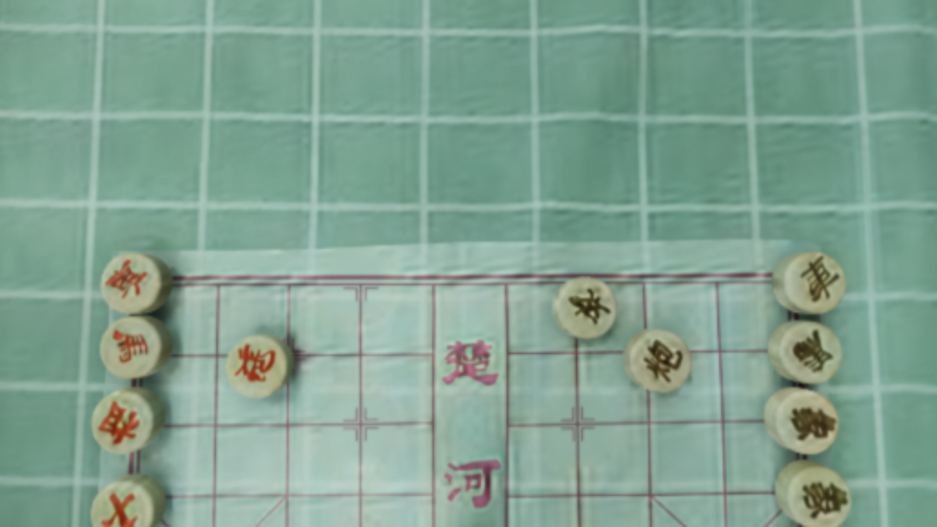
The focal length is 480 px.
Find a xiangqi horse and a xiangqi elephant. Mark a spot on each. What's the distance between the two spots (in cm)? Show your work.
Xiangqi horse: pixel (799, 342), depth ≈ 19.3 cm
Xiangqi elephant: pixel (131, 409), depth ≈ 19.1 cm
Gap in the image plane ≈ 26.8 cm
Depth gap = 19.3 - 19.1 = 0.2 cm
Straight-line distance = √(gap in the image plane² + depth gap²) = √(26.8² + 0.2²) = 26.8 cm
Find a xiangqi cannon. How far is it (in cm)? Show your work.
Location: (267, 358)
Edge pixels: (236, 388), (283, 341)
Span in pixels = √((283 - 236)² + (388 - 341)²) = 66 px
Physical span ≈ 2.6 cm
Distance = focal length × physical span / span in pixels = 480 × 2.6 / 66 = 18.9 cm
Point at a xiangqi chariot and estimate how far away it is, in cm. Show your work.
Location: (808, 278)
Edge pixels: (808, 252), (808, 313)
Span in pixels = 313 - 252 = 61 px
Physical span ≈ 2.5 cm
Distance = focal length × physical span / span in pixels = 480 × 2.5 / 61 = 19.7 cm
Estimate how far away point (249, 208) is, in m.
0.209
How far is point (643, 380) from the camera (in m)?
0.192
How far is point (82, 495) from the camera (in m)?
0.202
